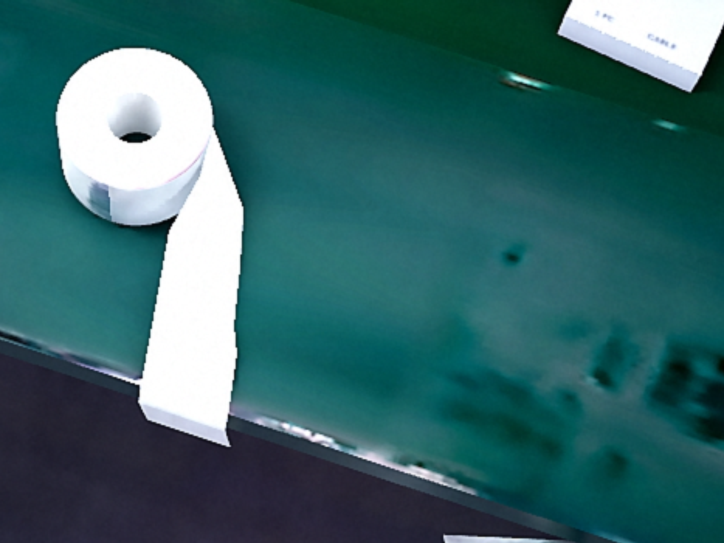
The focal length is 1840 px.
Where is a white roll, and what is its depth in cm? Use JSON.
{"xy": [165, 185], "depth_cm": 126.3}
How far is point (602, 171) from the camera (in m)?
1.35
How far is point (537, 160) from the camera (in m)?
1.35
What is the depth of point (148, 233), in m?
1.32
